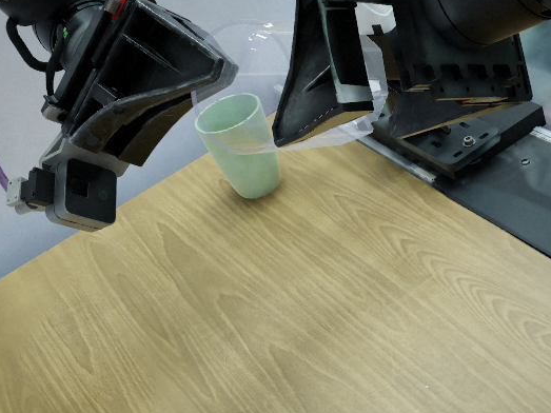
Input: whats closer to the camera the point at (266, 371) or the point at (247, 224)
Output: the point at (266, 371)
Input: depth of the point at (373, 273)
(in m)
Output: 0.909 metres
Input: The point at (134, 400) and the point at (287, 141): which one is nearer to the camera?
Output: the point at (287, 141)
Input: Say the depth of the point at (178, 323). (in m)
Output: 0.955 metres
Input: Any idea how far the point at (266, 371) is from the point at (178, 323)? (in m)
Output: 0.138 metres
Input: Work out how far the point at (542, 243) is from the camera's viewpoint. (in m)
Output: 0.855 metres
